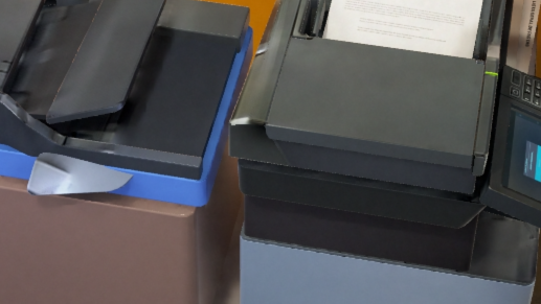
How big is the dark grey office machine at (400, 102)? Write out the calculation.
Actual span ~ 26.5 cm
Opposite edges: (277, 84), (477, 114)
Span in pixels = sqrt((477 - 277)**2 + (114 - 84)**2) = 202 px
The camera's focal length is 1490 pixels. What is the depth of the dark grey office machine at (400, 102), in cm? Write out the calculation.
Distance from the camera = focal length * actual span / span in pixels = 1490 * 26.5 / 202 = 195.5 cm
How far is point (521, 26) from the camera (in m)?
2.45
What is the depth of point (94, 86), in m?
2.09
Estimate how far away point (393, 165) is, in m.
1.92
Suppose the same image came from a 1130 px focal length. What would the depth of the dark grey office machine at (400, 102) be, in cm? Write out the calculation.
Distance from the camera = focal length * actual span / span in pixels = 1130 * 26.5 / 202 = 148.2 cm
